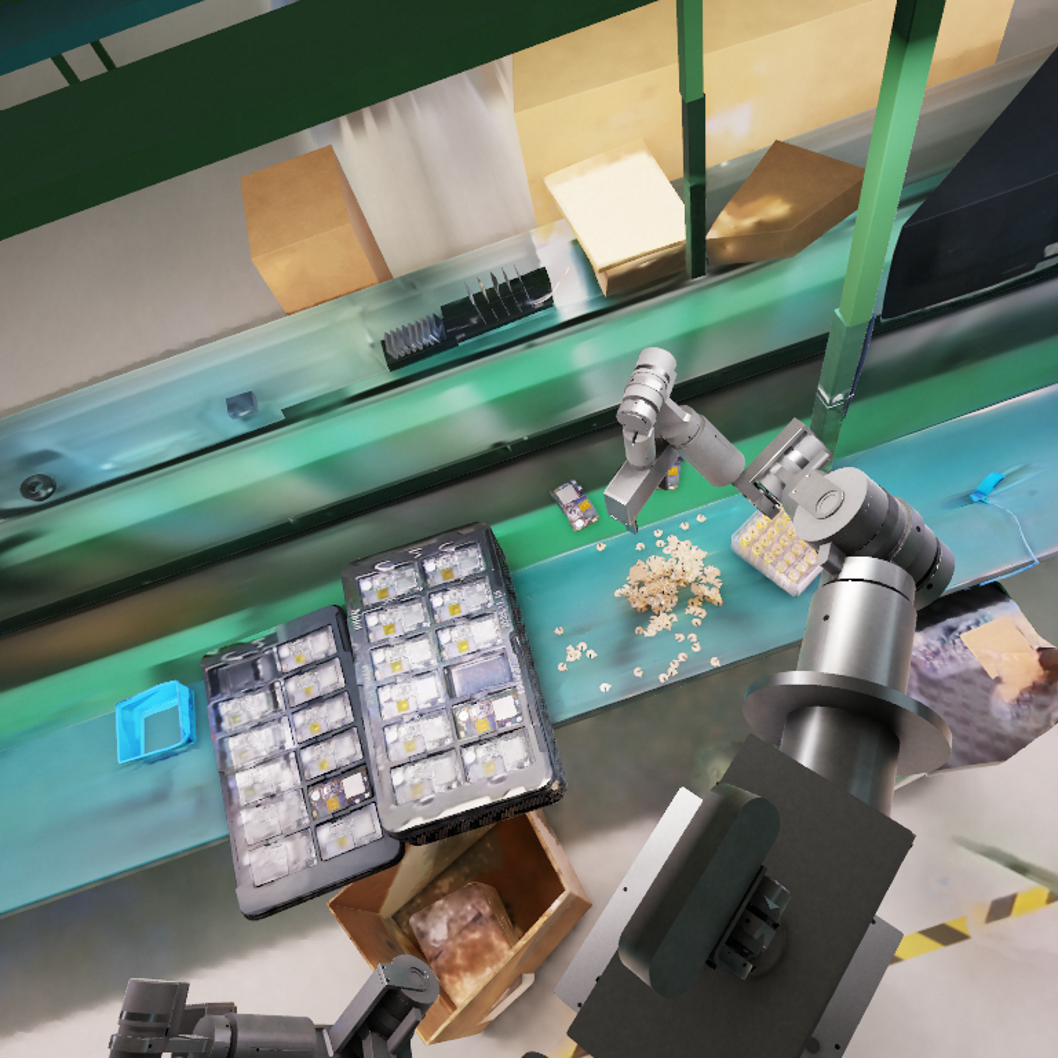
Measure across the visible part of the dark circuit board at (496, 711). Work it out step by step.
Physical span: about 13.0 cm
Edge pixels: (457, 725), (520, 704)
Apparent span = sqrt((520 - 457)^2 + (725 - 704)^2) = 66 px
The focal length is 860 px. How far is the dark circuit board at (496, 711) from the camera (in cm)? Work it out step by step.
Distance from the camera = focal length * physical span / apparent span = 860 * 13.0 / 66 = 169.4 cm
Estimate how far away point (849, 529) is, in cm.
100.8
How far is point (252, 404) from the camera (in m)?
2.305
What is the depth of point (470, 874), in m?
2.354
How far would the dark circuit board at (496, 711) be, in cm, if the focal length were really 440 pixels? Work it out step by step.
Distance from the camera = focal length * physical span / apparent span = 440 * 13.0 / 66 = 86.7 cm
